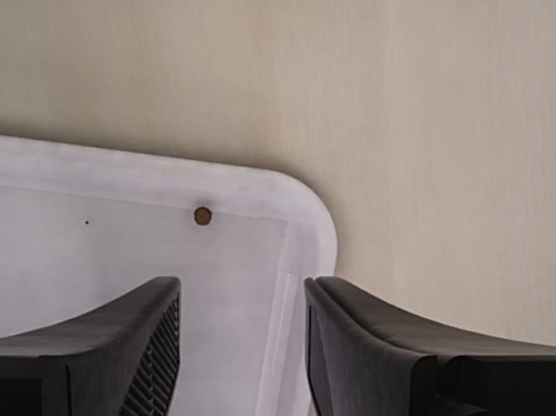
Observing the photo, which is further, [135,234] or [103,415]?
[135,234]

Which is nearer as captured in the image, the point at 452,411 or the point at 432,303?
the point at 452,411

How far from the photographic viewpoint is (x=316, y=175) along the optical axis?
0.564ft

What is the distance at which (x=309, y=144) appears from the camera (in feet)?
0.55

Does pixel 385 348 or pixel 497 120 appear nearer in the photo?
pixel 385 348

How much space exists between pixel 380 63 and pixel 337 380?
0.13 m

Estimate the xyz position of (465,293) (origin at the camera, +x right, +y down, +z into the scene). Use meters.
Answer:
(0.080, 0.036, 0.192)

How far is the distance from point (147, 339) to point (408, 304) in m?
0.14

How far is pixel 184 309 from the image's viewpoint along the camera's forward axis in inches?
6.99

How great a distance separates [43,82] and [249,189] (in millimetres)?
91

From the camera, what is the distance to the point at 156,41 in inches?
5.98

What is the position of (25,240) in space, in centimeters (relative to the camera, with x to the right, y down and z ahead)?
(-10.4, 1.3, 16.3)

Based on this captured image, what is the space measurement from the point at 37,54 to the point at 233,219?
0.10m

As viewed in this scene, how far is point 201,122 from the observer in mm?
162

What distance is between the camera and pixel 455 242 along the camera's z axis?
0.18 meters

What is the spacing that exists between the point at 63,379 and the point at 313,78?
14.4 cm

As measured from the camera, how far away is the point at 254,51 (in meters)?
0.16

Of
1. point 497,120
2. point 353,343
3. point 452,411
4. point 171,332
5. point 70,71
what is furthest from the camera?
point 497,120

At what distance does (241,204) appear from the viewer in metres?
0.17

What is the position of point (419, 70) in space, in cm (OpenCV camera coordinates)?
(5.5, -5.4, 16.5)

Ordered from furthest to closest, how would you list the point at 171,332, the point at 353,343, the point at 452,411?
the point at 171,332 → the point at 353,343 → the point at 452,411

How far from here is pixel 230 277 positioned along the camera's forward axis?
17.6 centimetres

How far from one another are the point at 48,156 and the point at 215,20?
81mm
